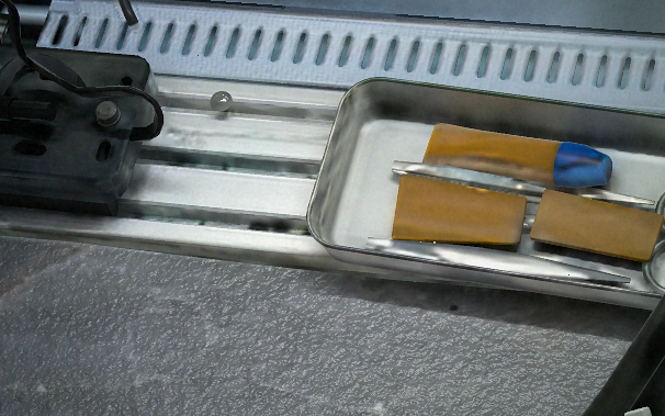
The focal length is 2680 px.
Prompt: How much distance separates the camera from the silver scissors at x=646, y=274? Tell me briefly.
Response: Maybe 113.7 centimeters.

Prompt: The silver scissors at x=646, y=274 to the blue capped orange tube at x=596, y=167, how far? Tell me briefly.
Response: Roughly 5.2 centimeters in a straight line.

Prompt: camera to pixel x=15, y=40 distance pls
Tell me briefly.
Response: Estimated at 119.3 centimeters.

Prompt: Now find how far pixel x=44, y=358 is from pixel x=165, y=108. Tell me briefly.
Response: Around 14.2 centimeters, point to point.

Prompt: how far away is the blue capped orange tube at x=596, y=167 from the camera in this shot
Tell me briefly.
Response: It's about 115.2 centimeters away.

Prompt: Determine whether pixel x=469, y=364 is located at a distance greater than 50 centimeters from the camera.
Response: Yes.

